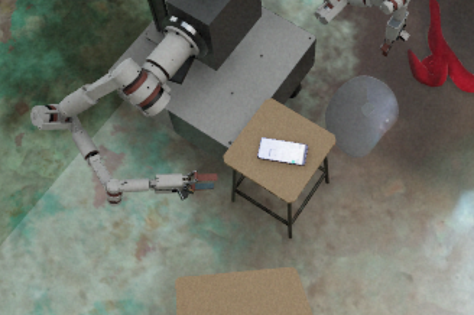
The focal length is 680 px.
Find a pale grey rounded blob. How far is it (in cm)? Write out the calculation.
Location: (364, 110)
Edges: (335, 93), (383, 134)
Apparent span = √((383 - 335)² + (134 - 93)²) = 63 px
Physical span ≈ 25.9 cm
Distance from the camera = focal length · physical span / apparent span = 680 · 25.9 / 63 = 279.6 cm
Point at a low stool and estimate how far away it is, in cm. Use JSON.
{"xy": [281, 117], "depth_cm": 236.2}
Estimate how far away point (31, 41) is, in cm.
302.4
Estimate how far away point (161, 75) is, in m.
2.025
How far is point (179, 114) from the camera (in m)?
2.416
